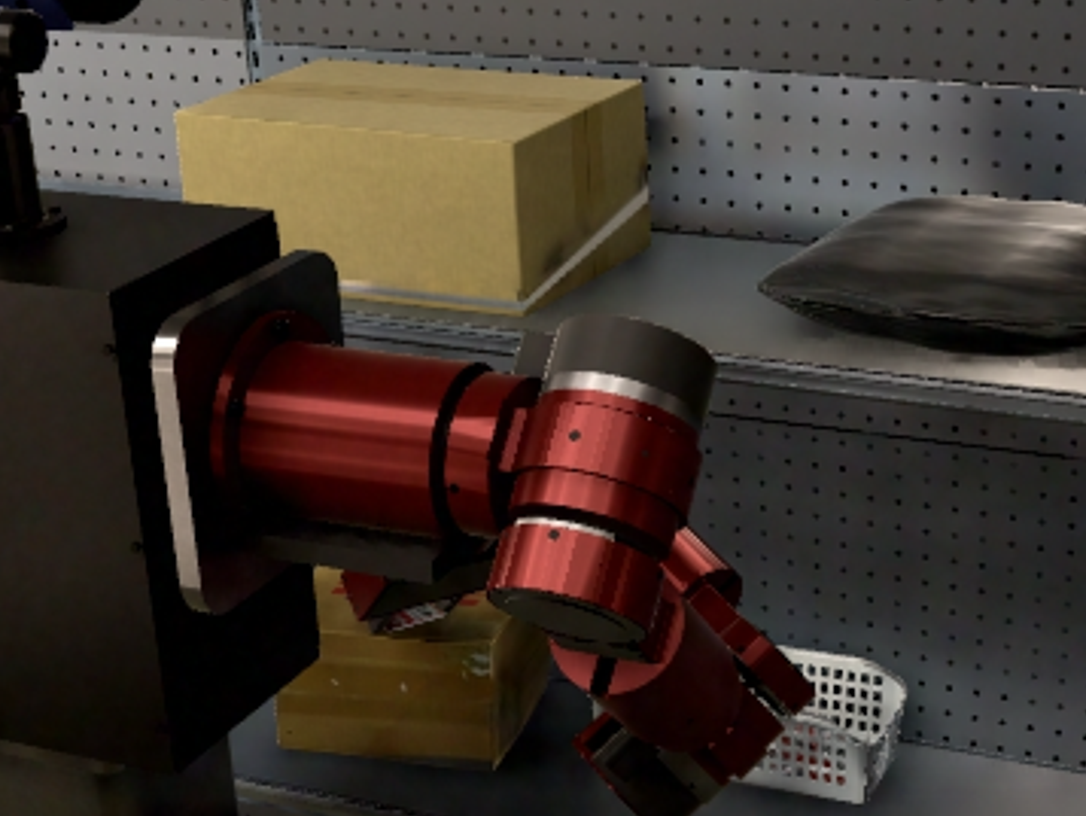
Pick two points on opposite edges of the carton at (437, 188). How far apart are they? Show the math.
Physical size ≈ 37.8 cm
Edge pixels: (180, 171), (650, 203)
Size in the image = √((650 − 180)² + (203 − 171)²) = 471 px
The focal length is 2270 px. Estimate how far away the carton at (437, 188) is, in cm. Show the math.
Depth = focal length × physical size ÷ size in the image = 2270 × 37.8 ÷ 471 = 182.2 cm
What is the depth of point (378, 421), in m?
1.317
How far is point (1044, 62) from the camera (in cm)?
171.3
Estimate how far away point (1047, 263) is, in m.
1.554
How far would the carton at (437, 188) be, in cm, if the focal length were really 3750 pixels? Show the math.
Depth = focal length × physical size ÷ size in the image = 3750 × 37.8 ÷ 471 = 301.0 cm
